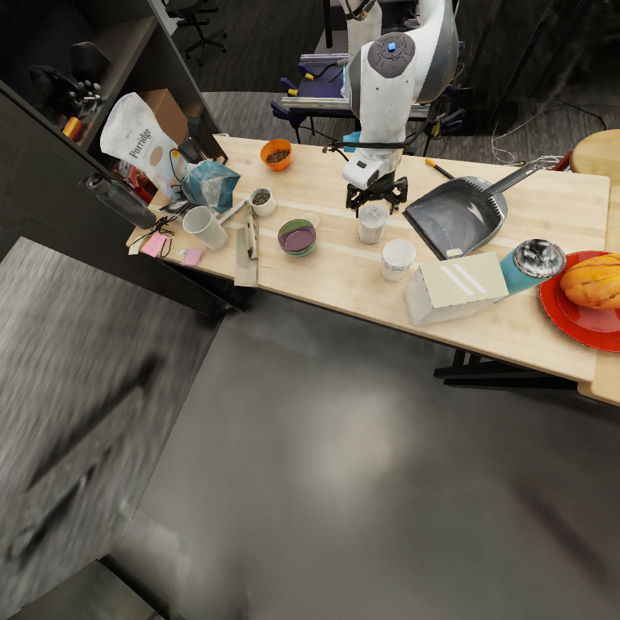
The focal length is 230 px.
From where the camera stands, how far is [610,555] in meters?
1.08

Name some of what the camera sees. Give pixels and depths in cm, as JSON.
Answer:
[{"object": "white cup", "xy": [211, 232], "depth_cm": 73.9}, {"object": "grey dustpan", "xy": [458, 215], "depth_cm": 69.5}, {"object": "lidded box", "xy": [465, 276], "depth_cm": 48.9}]

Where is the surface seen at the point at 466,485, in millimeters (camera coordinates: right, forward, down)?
(850, 1256, 955)

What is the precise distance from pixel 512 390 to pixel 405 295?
24.23 inches

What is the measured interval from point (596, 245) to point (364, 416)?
1258 mm

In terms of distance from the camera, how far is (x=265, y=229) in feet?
2.67

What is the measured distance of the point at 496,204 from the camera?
0.61 m

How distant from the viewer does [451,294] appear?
48.3 centimetres

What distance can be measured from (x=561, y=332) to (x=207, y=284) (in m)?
1.44

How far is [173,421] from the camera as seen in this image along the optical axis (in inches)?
66.29

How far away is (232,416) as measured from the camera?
1610 millimetres

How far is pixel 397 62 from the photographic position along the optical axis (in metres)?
0.33

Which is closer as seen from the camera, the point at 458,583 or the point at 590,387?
the point at 590,387

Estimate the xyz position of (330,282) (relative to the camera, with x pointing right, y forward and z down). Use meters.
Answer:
(0.064, 0.713, -0.086)

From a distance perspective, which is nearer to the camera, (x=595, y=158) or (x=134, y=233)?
(x=134, y=233)

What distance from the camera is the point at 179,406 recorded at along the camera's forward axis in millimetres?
1703

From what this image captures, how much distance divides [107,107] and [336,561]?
8.323ft

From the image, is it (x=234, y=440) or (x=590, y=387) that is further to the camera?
(x=234, y=440)
